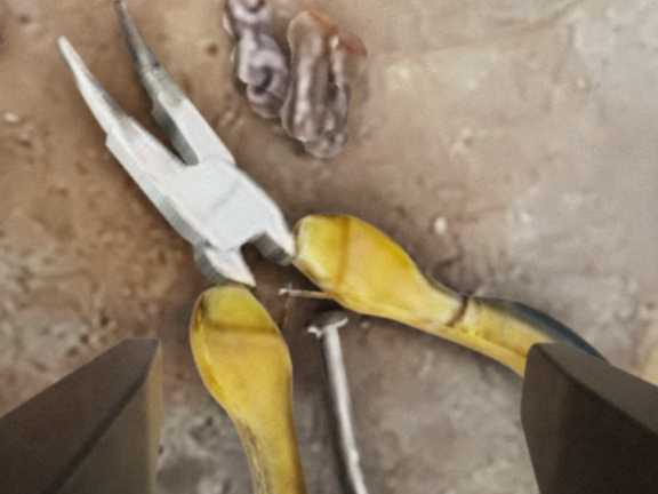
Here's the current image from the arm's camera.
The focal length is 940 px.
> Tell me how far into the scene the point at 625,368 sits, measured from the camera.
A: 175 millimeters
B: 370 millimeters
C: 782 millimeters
A
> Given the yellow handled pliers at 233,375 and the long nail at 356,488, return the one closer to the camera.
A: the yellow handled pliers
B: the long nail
A
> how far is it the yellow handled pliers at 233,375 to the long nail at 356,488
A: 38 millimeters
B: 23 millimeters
A
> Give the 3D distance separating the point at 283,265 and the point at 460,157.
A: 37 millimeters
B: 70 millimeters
A
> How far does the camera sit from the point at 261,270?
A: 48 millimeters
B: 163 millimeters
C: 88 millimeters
B
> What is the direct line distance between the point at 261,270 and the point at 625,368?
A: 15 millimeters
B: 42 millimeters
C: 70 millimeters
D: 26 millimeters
C
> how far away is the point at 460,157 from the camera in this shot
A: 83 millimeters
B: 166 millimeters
B
